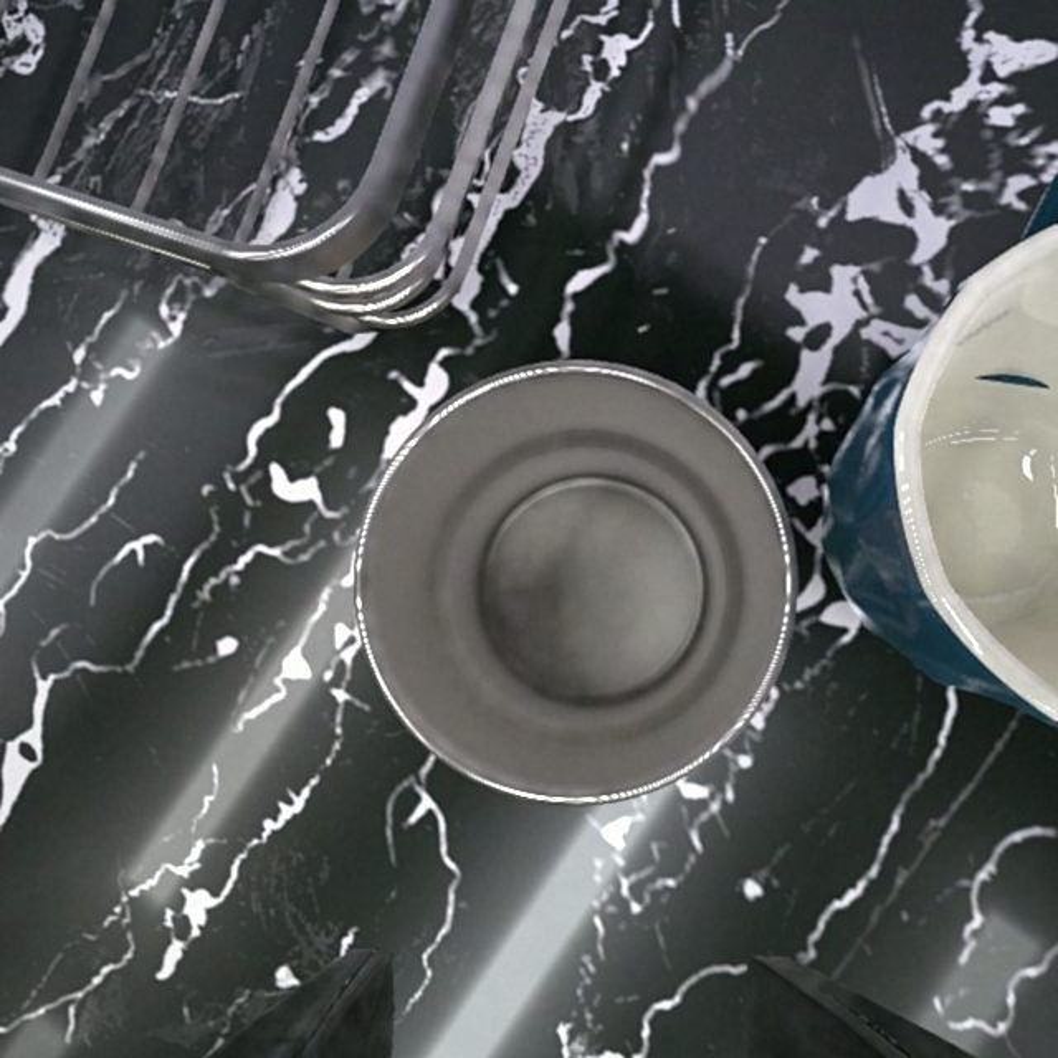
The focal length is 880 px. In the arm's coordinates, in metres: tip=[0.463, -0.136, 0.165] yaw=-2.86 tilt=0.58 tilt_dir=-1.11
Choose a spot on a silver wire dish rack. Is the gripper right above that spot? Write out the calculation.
Silver wire dish rack: at (339, 305)
Spot straight below the gripper: (607, 742)
Offset right in the image ≈ -0.056 m
Offset up in the image ≈ 0.103 m
Image right, in the arm's axes = (cos(yaw), sin(yaw)) = (cos(-2.86), sin(-2.86)) = (-0.961, -0.278)
Image up, in the arm's axes = (-sin(yaw), cos(yaw)) = (0.278, -0.961)
Move = offset right · image right + offset up · image up = -0.056 · (-0.961, -0.278) + 0.103 · (0.278, -0.961) = (0.082, -0.083) m
New position = tip + move = (0.463, -0.136) + (0.082, -0.083) = (0.545, -0.219) m
Distance to move = √(0.082² + (-0.083)²) = 0.117 m
Lined up (within 0.02 m)? 0.117 ≥ 0.02, so no
